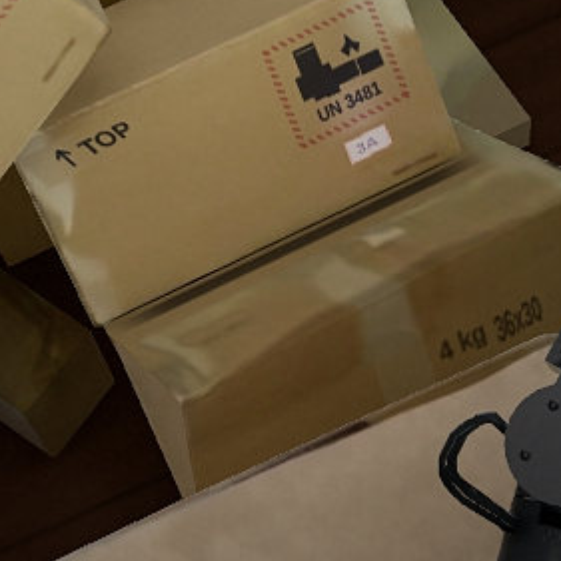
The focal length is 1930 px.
What's the camera depth reading for the spot at pixel x=496, y=316, in meters? A rough figure will do.
1.4m
depth of the spot at pixel x=268, y=202
Give it in meters. A rough figure will do.
1.5m
From the camera's viewpoint, is the spot at pixel x=444, y=96 closer in than the spot at pixel x=458, y=310? Return a boolean.
false
In this picture, how far from the camera is the spot at pixel x=452, y=136, in meters? A rough figure will do.
1.5m
how far away is the spot at pixel x=40, y=312 from the camera in this shot
Give it in meters. A rough figure will do.
1.5m
